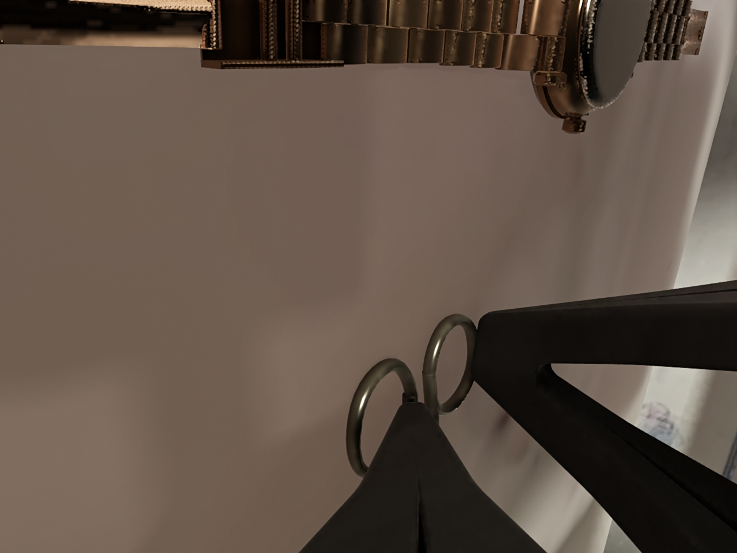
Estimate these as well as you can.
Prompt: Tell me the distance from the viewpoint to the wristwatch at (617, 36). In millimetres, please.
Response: About 117 millimeters

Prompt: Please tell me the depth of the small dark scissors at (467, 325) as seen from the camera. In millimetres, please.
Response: About 121 millimeters

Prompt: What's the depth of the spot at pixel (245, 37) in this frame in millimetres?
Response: About 64 millimeters

